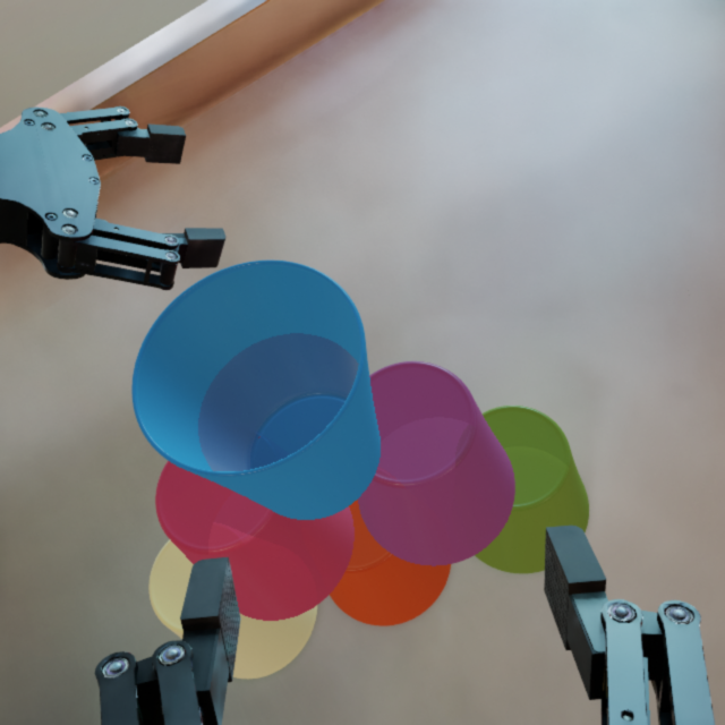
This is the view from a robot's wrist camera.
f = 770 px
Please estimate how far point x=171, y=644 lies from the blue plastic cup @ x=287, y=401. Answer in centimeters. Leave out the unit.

14

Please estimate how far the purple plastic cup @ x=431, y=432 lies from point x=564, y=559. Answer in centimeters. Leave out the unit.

15

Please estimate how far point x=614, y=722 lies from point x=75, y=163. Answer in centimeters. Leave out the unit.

32

